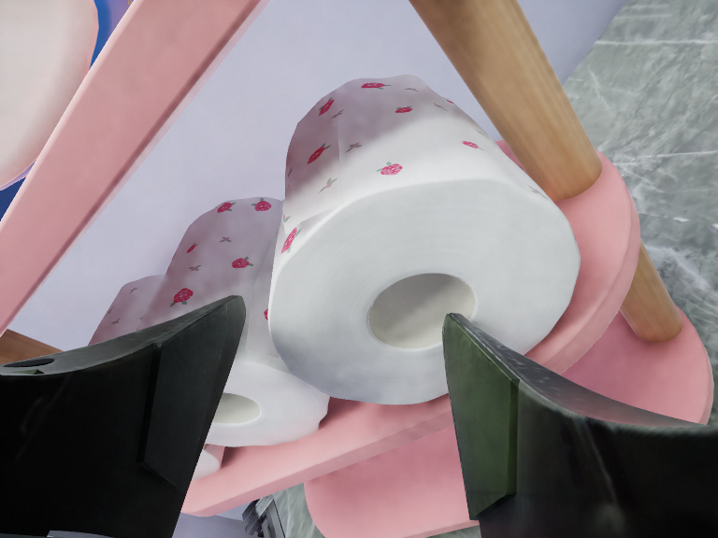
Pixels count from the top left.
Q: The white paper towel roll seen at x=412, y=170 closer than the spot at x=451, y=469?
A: yes
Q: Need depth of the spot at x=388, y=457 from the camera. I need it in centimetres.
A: The spot at x=388, y=457 sits about 37.7 cm away.
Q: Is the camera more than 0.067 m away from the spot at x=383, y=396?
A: yes
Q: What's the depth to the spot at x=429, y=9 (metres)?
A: I'd estimate 0.138 m.
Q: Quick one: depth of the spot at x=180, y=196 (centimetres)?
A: About 40.6 cm.
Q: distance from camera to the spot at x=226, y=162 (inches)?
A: About 16.2 in from the camera.
